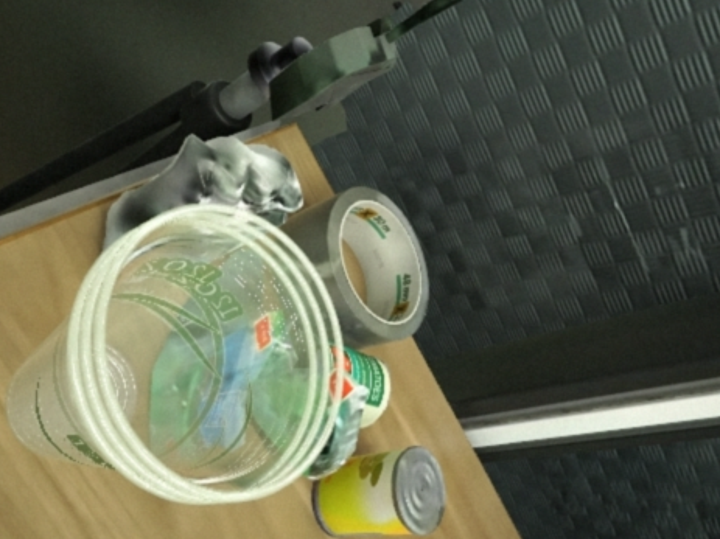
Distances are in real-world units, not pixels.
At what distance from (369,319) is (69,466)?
0.173 metres

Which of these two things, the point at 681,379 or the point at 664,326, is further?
the point at 664,326

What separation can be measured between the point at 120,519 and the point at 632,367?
0.342m

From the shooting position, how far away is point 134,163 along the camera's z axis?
1.690 feet

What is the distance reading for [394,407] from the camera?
1.435 feet

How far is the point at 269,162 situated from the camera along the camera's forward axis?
0.294m

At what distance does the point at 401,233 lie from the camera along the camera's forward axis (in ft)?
1.393

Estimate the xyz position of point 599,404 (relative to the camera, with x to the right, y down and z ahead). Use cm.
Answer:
(18.2, 10.2, 44.8)

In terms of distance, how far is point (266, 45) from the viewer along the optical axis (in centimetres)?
42.6

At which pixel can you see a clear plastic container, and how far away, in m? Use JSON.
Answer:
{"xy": [187, 403], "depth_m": 0.257}

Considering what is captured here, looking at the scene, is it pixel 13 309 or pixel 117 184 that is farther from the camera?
pixel 117 184

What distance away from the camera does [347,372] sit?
332mm

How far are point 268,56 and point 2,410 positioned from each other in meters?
0.283

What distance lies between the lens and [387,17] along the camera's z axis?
37.2cm

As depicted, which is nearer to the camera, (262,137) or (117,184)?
(117,184)

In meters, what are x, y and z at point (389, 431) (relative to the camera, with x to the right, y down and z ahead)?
(0.021, 0.115, 0.426)

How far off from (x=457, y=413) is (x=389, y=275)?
160 mm

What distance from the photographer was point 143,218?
0.283 meters

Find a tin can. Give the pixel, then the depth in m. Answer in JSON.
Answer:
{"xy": [419, 504], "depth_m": 0.326}
